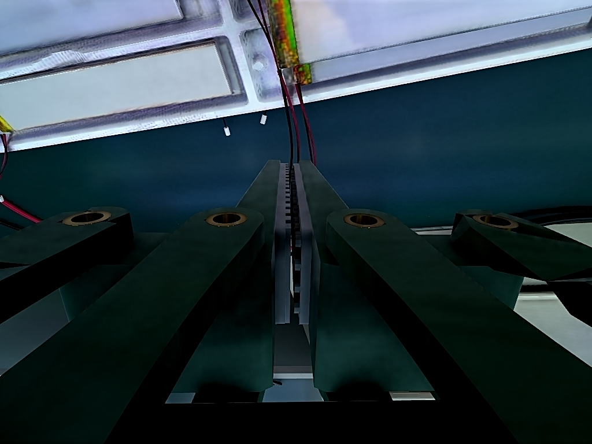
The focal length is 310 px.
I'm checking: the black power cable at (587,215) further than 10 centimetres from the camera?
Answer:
yes
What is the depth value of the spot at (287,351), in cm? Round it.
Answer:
Depth: 56 centimetres.
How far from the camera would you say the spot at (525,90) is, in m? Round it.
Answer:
I'd estimate 0.17 metres.
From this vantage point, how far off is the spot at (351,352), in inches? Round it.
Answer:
I'd say 2 inches.
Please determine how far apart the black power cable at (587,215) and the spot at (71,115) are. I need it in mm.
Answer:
I'd say 337 millimetres.
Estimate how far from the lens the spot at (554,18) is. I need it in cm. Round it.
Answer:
It's about 13 centimetres away.
